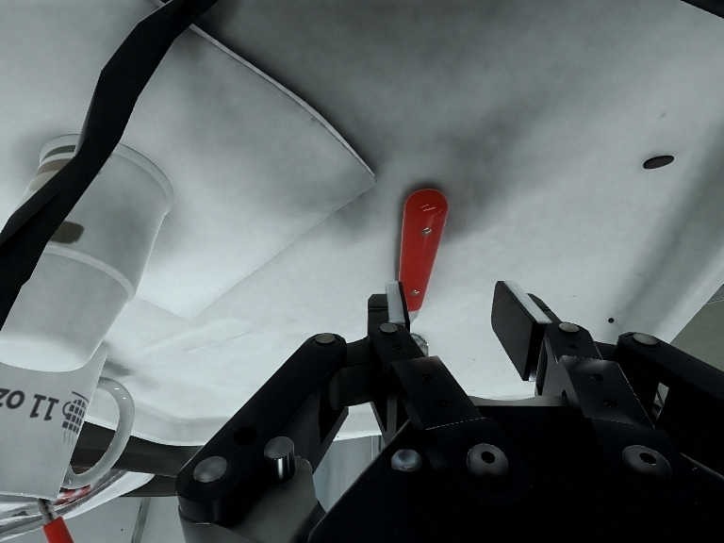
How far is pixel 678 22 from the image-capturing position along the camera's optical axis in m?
0.113

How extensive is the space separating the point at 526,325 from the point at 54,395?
0.264 m

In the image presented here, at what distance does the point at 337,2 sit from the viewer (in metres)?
0.108

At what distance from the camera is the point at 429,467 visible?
77 millimetres

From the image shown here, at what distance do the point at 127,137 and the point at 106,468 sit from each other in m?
0.258

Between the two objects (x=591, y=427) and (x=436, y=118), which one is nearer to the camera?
(x=591, y=427)

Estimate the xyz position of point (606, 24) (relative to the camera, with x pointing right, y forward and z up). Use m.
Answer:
(0.067, 0.113, 0.067)

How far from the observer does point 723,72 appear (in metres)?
0.125

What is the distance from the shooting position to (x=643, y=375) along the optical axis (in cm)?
11.1

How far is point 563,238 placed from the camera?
7.58 inches

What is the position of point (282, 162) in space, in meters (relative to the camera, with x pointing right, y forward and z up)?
(-0.027, 0.143, 0.037)

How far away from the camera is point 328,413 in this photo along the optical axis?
11.8 centimetres

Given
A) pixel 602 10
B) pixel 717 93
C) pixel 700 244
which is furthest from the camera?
pixel 700 244

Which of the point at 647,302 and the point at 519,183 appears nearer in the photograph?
the point at 519,183

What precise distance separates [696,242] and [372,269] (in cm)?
14.0

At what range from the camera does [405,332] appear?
0.396 feet

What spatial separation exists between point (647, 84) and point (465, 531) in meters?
0.137

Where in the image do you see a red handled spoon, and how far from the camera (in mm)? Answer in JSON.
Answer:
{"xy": [424, 238], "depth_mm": 173}
